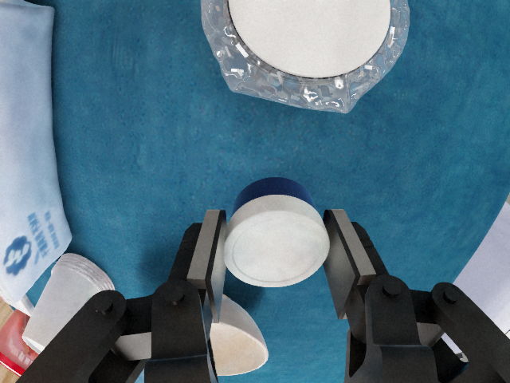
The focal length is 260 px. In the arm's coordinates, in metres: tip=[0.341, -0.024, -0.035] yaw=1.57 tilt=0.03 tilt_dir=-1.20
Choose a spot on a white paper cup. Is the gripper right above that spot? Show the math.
White paper cup: at (61, 285)
Going straight down, the gripper lands at: (273, 205)
Offset right in the image ≈ -0.187 m
Offset up in the image ≈ -0.101 m
Image right, in the arm's axes = (cos(yaw), sin(yaw)) = (cos(1.57), sin(1.57)) = (0.001, 1.000)
Image up, in the arm's axes = (-sin(yaw), cos(yaw)) = (-1.000, 0.001)
Move = offset right × image right + offset up × image up = -0.187 × (0.001, 1.000) + (-0.101) × (-1.000, 0.001) = (0.101, -0.187) m
Target = tip + move = (0.341, -0.024) + (0.101, -0.187) = (0.442, -0.211) m
Length of the move = √(0.101² + (-0.187)²) = 0.213 m
Lined up (within 0.02 m)? 0.213 ≥ 0.02, so no
